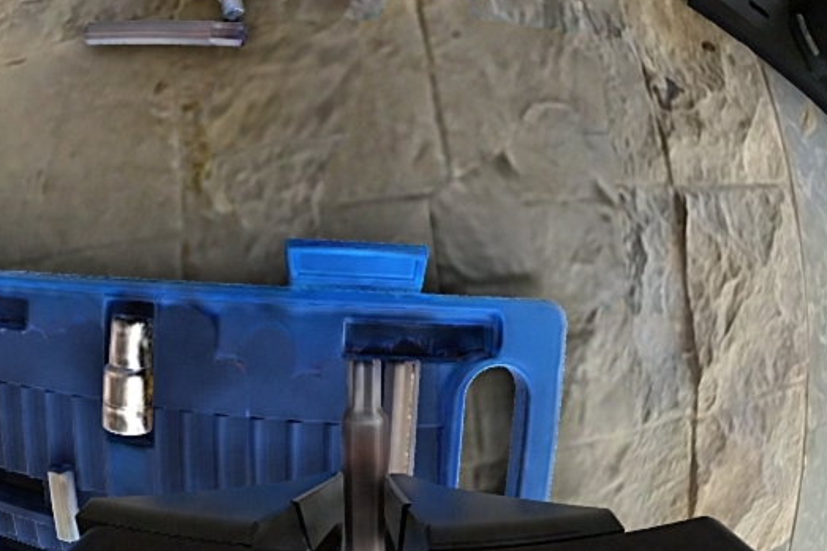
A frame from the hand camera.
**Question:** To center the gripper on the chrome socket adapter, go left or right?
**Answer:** left

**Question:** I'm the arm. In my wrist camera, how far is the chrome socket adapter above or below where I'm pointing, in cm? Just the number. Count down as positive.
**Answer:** -1

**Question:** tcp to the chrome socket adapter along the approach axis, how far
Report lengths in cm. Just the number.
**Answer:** 3

